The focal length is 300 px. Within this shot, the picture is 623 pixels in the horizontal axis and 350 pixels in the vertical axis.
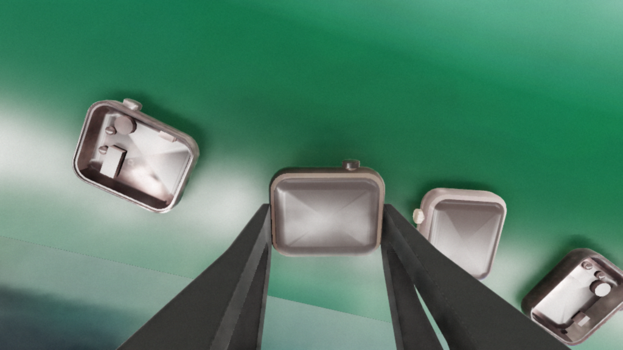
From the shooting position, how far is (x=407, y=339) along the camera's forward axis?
0.097 m

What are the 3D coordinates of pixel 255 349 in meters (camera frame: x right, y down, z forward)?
(-0.018, 0.056, 0.096)

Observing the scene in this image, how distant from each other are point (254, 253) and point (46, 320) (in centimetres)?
14.8

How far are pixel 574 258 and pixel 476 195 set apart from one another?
6.0cm

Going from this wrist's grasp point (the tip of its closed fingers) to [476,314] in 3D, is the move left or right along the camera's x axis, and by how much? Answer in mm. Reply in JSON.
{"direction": "right", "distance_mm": 29}

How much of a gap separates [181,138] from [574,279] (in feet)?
0.653

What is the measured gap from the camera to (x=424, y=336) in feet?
0.320

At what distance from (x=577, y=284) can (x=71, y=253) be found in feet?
0.827

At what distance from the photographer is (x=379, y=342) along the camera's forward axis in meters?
0.162

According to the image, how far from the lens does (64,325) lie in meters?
0.157

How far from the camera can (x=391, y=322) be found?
159 millimetres

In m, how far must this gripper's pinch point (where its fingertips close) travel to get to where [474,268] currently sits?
0.077

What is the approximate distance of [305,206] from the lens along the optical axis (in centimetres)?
11.3

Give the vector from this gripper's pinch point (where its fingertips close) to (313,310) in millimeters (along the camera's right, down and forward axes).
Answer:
(-5, 55, 35)

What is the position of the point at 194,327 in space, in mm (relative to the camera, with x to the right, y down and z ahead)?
(-23, 30, 59)

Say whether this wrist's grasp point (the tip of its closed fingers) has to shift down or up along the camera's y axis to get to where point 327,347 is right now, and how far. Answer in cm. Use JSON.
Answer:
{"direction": "down", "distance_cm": 7.8}

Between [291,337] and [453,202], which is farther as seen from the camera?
[291,337]

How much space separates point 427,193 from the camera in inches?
5.43

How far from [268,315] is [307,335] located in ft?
0.079

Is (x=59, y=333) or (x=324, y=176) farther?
(x=59, y=333)

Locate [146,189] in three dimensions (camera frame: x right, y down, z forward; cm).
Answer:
(-7.4, 0.6, 13.5)

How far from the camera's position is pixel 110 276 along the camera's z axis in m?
0.150

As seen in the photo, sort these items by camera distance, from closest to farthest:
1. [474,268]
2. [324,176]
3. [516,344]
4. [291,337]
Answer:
[516,344] → [324,176] → [474,268] → [291,337]

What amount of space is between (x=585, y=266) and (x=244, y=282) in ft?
0.548

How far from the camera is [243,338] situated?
0.097 m

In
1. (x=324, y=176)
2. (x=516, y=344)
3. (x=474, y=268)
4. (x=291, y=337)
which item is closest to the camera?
(x=516, y=344)

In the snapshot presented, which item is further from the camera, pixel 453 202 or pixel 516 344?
pixel 453 202
